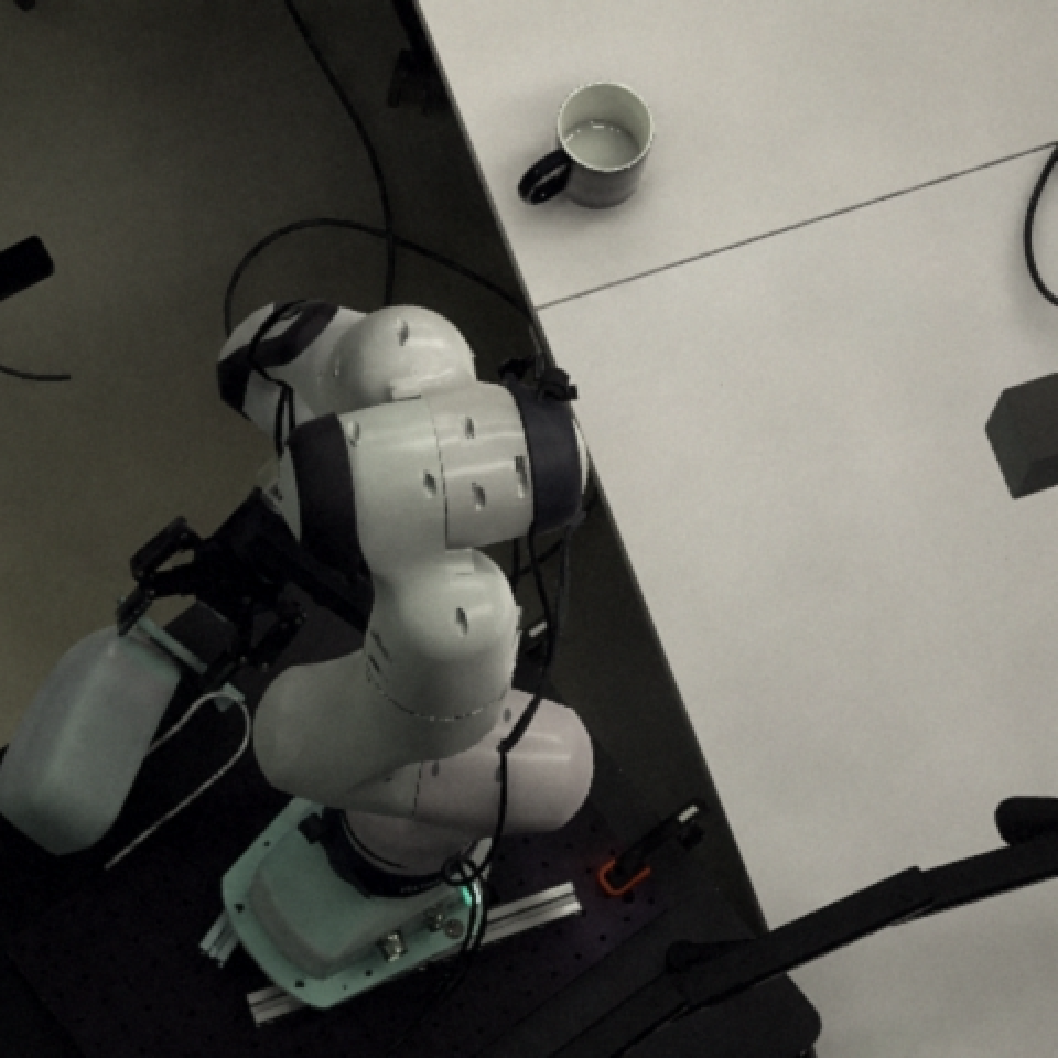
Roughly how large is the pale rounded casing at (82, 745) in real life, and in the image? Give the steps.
True size ~ 20.1 cm
Edges: (28, 835), (156, 624)
Apparent size = sqrt((156 - 28)**2 + (835 - 624)**2) = 247 px
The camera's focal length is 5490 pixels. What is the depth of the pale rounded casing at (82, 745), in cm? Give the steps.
Distance from the camera = focal length * true size / apparent size = 5490 * 20.1 / 247 = 446.8 cm
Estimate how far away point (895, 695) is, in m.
4.586
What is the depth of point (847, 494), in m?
4.634
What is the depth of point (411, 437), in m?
3.846
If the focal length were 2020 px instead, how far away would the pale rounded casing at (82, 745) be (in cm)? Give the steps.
Distance from the camera = focal length * true size / apparent size = 2020 * 20.1 / 247 = 164.4 cm
